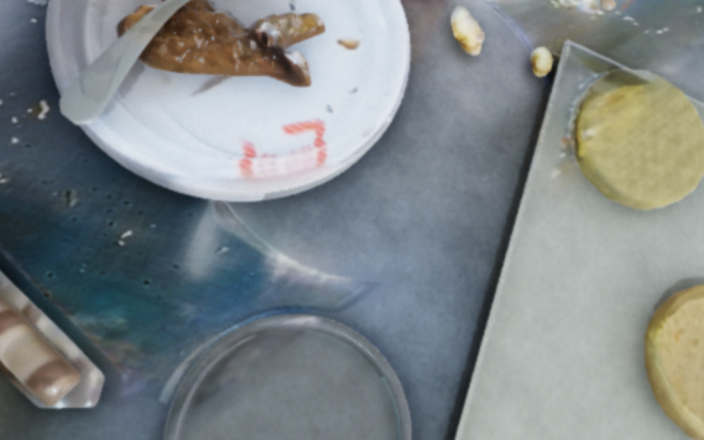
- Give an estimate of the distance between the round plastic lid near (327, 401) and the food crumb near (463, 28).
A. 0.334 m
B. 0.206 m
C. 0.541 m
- B. 0.206 m
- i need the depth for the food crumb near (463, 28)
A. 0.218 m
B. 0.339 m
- B. 0.339 m
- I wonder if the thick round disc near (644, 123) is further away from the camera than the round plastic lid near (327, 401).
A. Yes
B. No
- A. Yes
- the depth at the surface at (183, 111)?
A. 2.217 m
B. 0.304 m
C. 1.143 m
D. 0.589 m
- B. 0.304 m
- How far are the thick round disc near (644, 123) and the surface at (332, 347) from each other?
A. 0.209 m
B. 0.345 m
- A. 0.209 m
